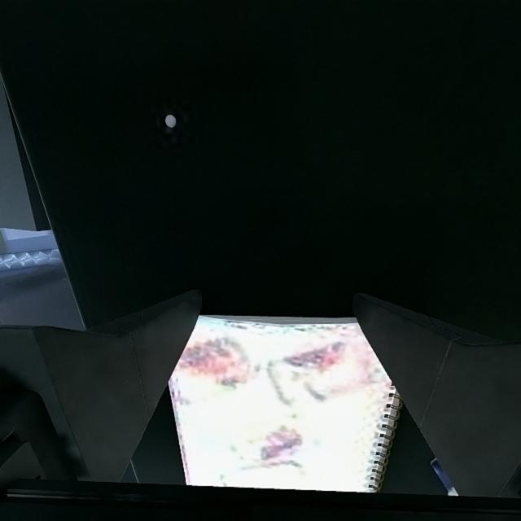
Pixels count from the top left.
**Is the tool tip closer to the spot at pixel (30, 65) or the spot at pixel (112, 199)?**
The spot at pixel (112, 199).

**The gripper tips — how far from the spot at pixel (190, 119)?**
101 millimeters.

